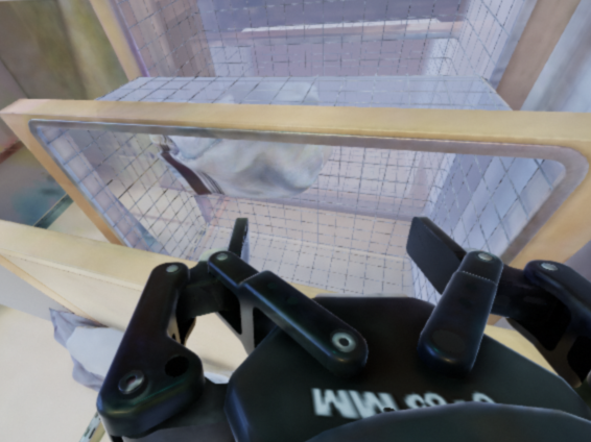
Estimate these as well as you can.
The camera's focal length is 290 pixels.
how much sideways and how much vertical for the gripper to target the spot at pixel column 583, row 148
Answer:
Right 16.5 centimetres, up 3.6 centimetres.
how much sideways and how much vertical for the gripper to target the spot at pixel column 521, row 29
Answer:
Right 23.4 centimetres, up 12.3 centimetres.
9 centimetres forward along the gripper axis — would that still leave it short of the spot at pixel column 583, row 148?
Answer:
No.
